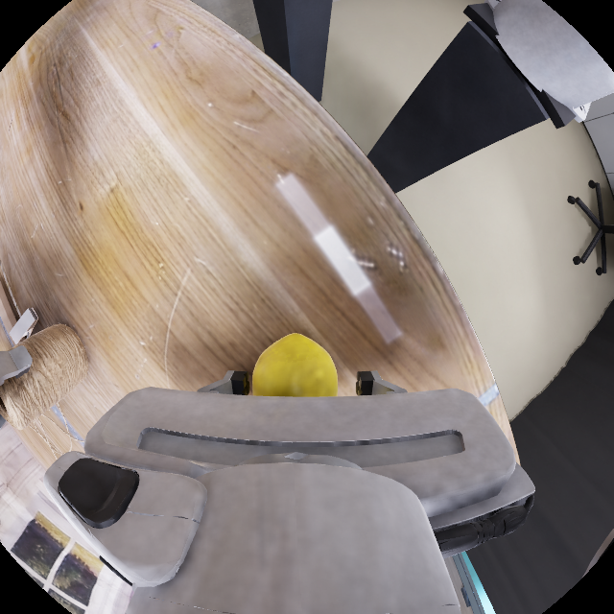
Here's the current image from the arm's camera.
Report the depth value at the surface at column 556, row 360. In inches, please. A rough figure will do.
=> 46 inches, roughly.
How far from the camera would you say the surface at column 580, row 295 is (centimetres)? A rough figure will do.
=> Roughly 107 centimetres from the viewpoint.
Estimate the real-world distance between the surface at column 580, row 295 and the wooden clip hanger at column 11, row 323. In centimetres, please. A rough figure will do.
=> Straight line: 234 centimetres.
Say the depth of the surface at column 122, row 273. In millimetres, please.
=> Around 190 millimetres.
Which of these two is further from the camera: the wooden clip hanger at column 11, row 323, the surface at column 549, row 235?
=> Looks like the surface at column 549, row 235.
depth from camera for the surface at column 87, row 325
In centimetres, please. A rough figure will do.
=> Around 20 centimetres.
